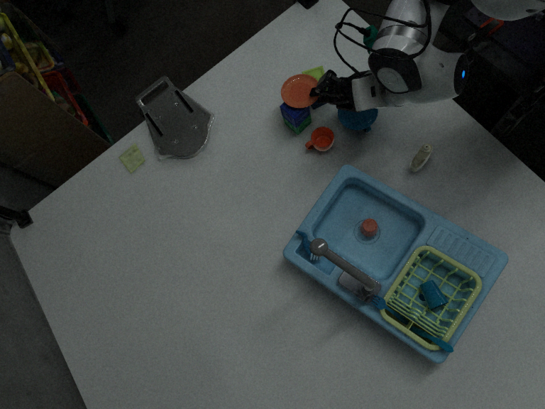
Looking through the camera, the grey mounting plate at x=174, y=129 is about 114 cm away.
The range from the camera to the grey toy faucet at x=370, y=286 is 74 cm.
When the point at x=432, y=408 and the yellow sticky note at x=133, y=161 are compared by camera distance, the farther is the yellow sticky note at x=133, y=161.
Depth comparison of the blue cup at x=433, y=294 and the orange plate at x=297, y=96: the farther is the orange plate.
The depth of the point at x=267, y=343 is 97 cm.
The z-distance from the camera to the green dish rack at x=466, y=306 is 83 cm.
